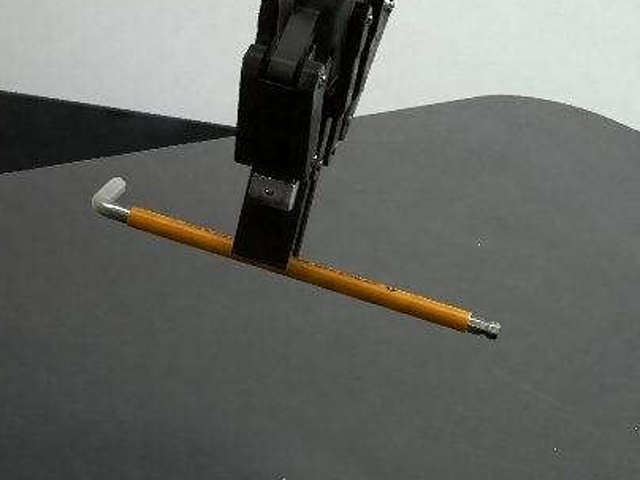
Estimate how far from the lens the orange hex key near (x=433, y=314) is. [feet] No need to be exact. Leave out the unit.
=> 5
Which lies at a shorter distance from the camera: pixel (x=243, y=81) or pixel (x=243, y=184)?
=> pixel (x=243, y=81)
Give me the depth of pixel (x=205, y=26). [feet] No need to be exact. Leave out the unit.
=> 8
Along the viewing direction, how far away is pixel (x=254, y=312) in feet? No need to be exact. Leave out the unit.
=> 6
Estimate the distance that separates pixel (x=243, y=184) and pixel (x=243, y=81). [feet] No need to be exact. Leave out the unit.
=> 2
Tell me how far into the scene pixel (x=181, y=127) sits, measured from the camera. [feet] No need to be exact. Leave out the unit.
=> 8
